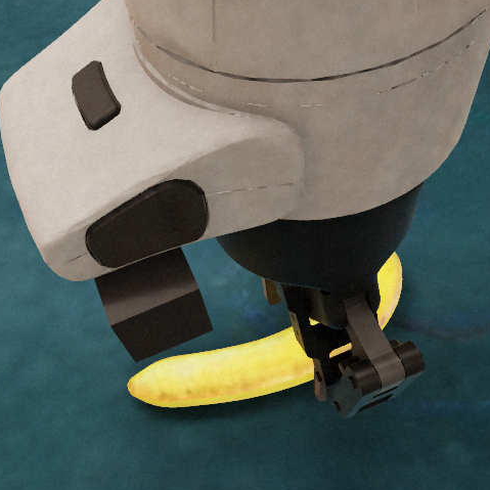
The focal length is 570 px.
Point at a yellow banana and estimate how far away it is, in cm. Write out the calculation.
Pixel: (262, 374)
Edges: (214, 350), (227, 401)
Size in the image = sqrt((227 - 214)**2 + (401 - 350)**2) = 53 px
Physical size ~ 3.1 cm
Distance from the camera = focal length * physical size / size in the image = 570 * 3.1 / 53 = 33.3 cm
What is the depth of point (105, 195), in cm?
12.9
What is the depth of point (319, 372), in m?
0.259
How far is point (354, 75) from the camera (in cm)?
10.9
